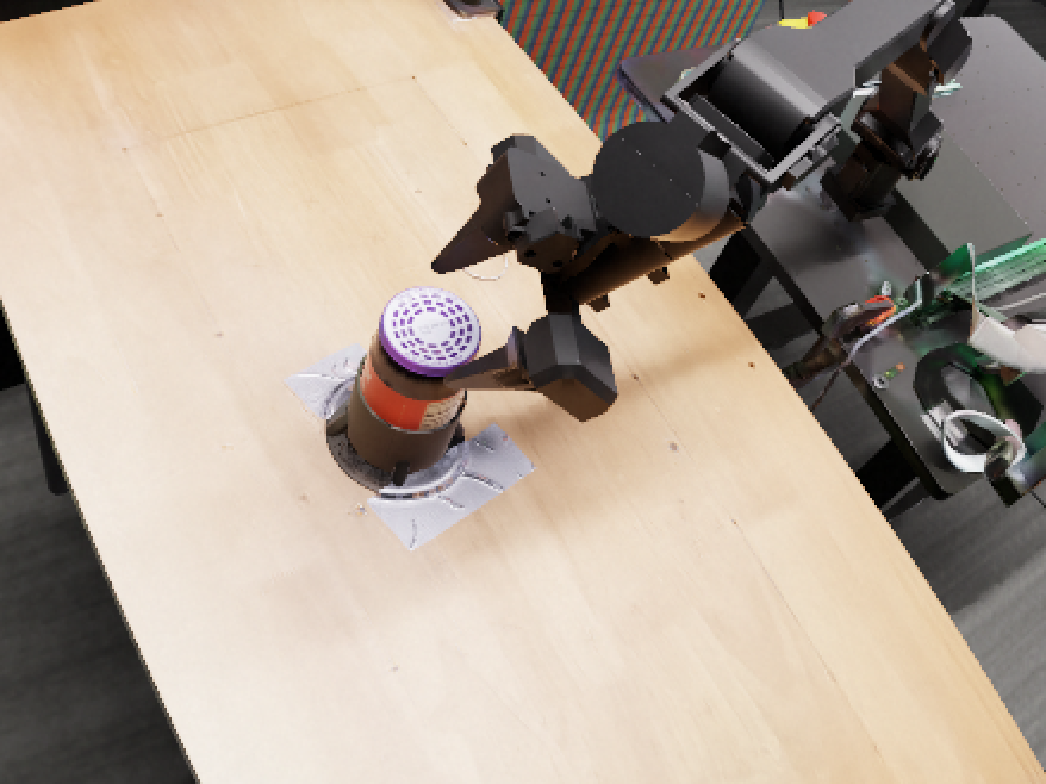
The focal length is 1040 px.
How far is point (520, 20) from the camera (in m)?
1.660
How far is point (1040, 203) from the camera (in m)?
1.164
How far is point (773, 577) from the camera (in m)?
0.767
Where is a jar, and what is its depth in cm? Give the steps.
Position in the image: (418, 413)
Edges: (364, 363), (445, 421)
Apparent span = √((445 − 364)² + (421 − 363)²) = 100 px
Actual span ≈ 6.8 cm
Depth = focal length × actual span / apparent span = 1040 × 6.8 / 100 = 70.7 cm
